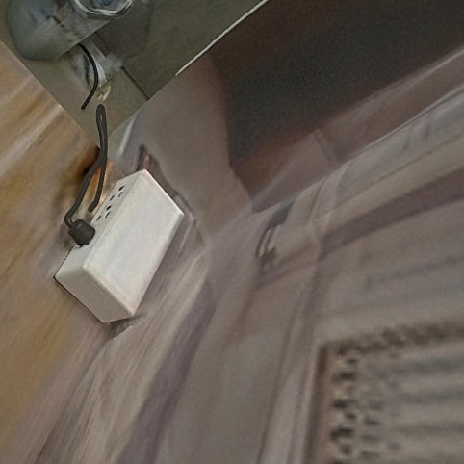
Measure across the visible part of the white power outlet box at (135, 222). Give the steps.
Real span ~ 10.6 cm
Edge pixels: (73, 204), (174, 234)
Apparent span = sqrt((174 - 73)**2 + (234 - 204)**2) = 105 px
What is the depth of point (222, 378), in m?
0.314
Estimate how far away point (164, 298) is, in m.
0.500
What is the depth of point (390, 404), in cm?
22.7
